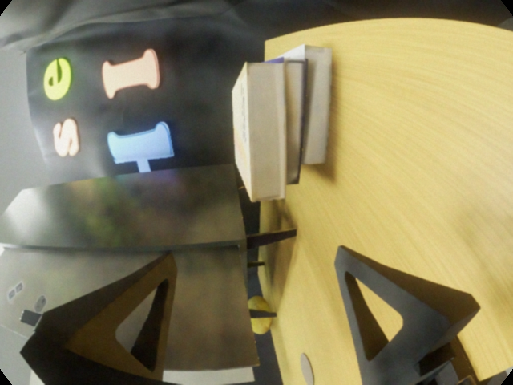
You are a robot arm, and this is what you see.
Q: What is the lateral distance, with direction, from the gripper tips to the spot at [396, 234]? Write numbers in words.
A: Right by one hundred thirty-five millimetres
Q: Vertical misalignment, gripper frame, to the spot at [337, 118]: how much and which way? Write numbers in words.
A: Up by sixty millimetres
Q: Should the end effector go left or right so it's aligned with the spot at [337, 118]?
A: Right
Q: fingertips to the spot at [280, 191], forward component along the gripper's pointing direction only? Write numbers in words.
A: One hundred sixty-three millimetres
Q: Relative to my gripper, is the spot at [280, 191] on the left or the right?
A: Right
